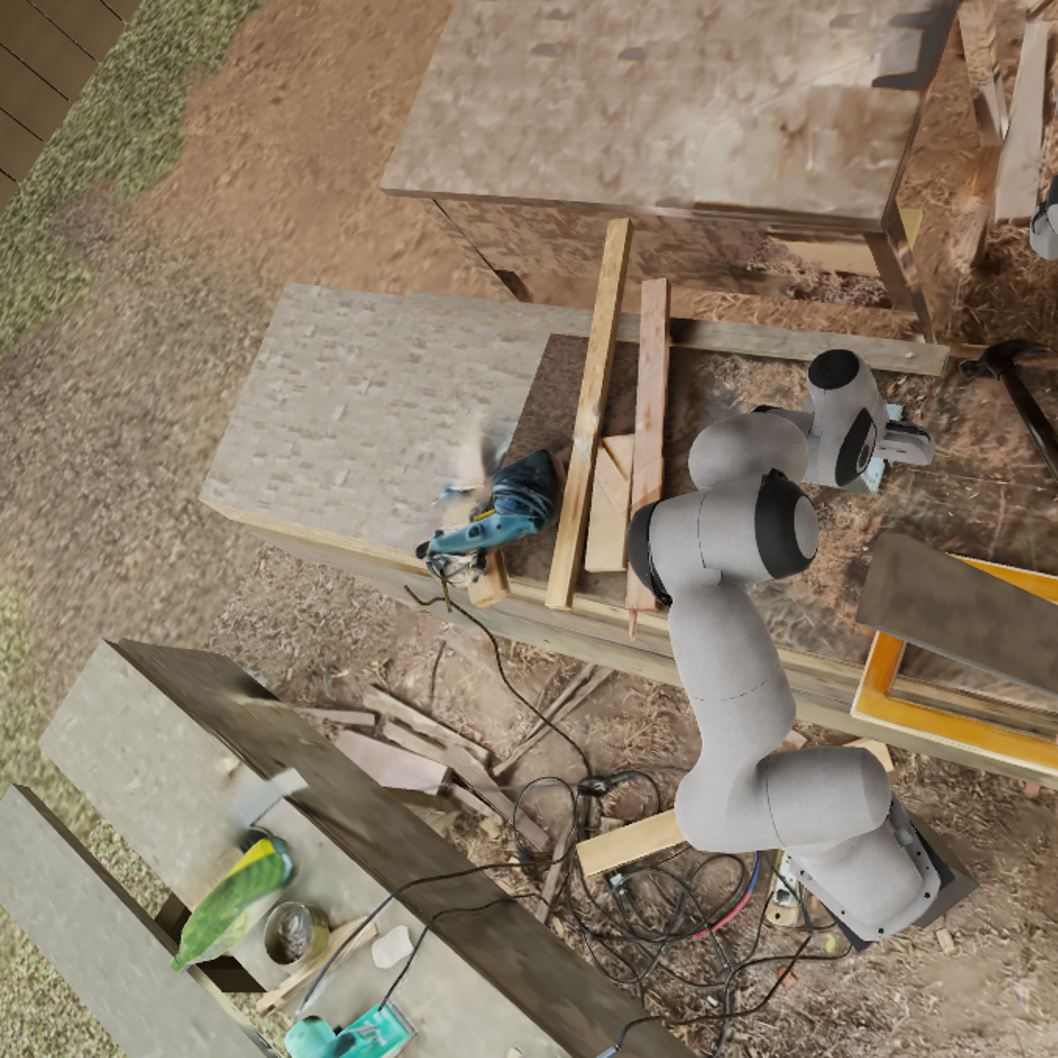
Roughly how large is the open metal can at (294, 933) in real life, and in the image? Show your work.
Actual size ≈ 12.0 cm
Opposite edges: (264, 933), (329, 933)
Size in the image = 329 − 264 = 65 px
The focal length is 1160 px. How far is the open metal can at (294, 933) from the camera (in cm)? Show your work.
Depth = focal length × actual size / size in the image = 1160 × 12.0 / 65 = 214.2 cm
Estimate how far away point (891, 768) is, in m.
2.439
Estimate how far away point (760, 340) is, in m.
1.947
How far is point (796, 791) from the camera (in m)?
1.312
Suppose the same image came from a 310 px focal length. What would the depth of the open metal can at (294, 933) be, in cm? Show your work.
Depth = focal length × actual size / size in the image = 310 × 12.0 / 65 = 57.2 cm
